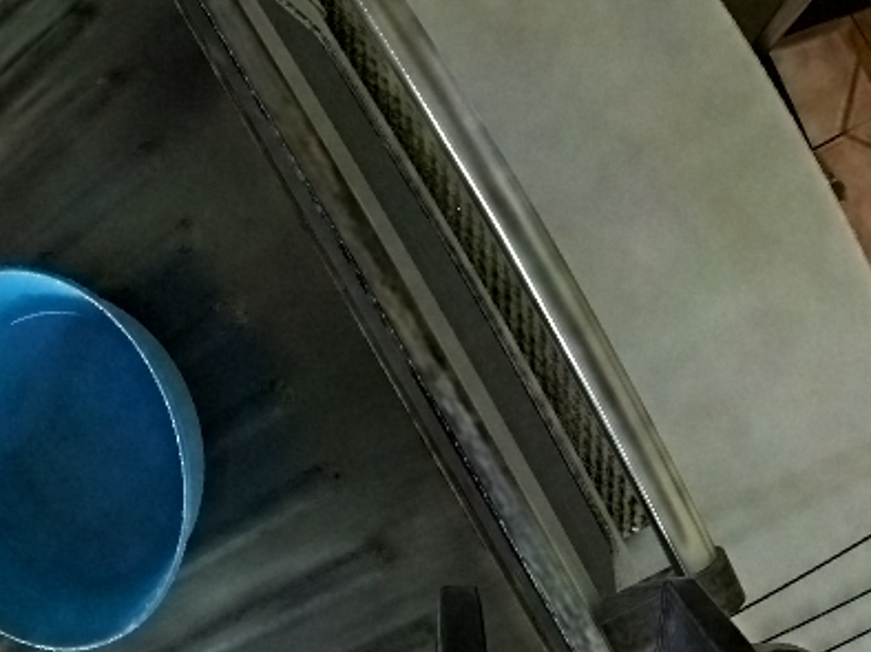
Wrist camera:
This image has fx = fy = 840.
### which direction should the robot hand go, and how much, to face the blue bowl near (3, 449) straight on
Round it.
Left by 7 inches, then up by 0 inches.

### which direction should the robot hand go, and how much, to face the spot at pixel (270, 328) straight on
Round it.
Left by 3 inches, then up by 2 inches.

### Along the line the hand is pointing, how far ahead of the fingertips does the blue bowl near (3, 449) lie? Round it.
4 inches.

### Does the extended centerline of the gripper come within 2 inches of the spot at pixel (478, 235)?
No.

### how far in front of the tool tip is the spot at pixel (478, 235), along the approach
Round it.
13 inches.

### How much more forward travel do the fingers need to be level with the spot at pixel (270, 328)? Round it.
4 inches.

